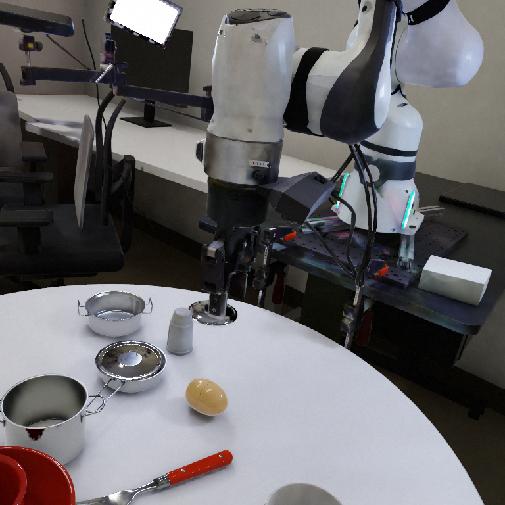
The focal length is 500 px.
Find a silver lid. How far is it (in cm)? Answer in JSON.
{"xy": [146, 363], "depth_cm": 72.9}
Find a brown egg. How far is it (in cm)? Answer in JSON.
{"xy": [217, 396], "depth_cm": 66.8}
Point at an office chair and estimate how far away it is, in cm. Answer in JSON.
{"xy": [25, 254], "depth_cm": 157.0}
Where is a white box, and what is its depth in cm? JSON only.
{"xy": [454, 277], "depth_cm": 86.4}
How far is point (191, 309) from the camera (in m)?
0.938
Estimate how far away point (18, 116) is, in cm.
217.8
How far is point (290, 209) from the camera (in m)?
0.513
